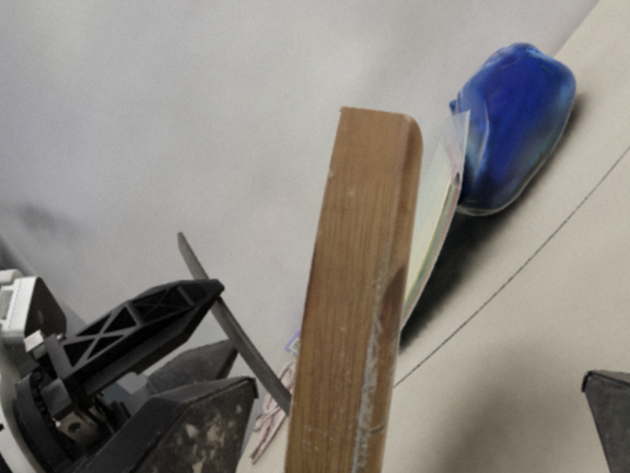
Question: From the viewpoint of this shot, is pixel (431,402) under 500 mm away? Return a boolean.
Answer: True

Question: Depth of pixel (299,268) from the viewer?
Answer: ~819 mm

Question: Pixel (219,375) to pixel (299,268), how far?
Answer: ~630 mm

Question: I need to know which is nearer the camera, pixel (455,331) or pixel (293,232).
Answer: Pixel (455,331)

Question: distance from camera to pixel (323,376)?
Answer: ~107 mm

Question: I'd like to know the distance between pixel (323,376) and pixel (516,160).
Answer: ~281 mm

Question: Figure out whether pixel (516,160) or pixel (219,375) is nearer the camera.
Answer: Pixel (219,375)

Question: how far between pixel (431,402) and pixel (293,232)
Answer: ~547 mm

